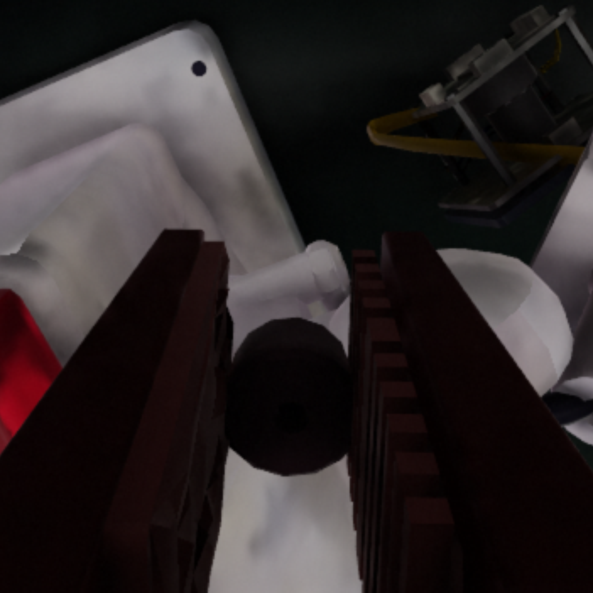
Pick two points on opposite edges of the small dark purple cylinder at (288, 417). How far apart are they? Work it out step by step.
True span ≈ 1.5 cm
Opposite edges: (288, 318), (288, 476)
Apparent span = 476 - 318 = 158 px
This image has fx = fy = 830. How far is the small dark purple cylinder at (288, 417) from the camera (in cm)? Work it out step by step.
Distance = focal length × true span / apparent span = 830 × 1.5 / 158 = 7.9 cm
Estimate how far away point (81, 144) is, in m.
0.258
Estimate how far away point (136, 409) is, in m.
0.045
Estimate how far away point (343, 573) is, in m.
0.154
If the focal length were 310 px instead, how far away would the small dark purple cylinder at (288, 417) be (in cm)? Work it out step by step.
Distance = focal length × true span / apparent span = 310 × 1.5 / 158 = 2.9 cm
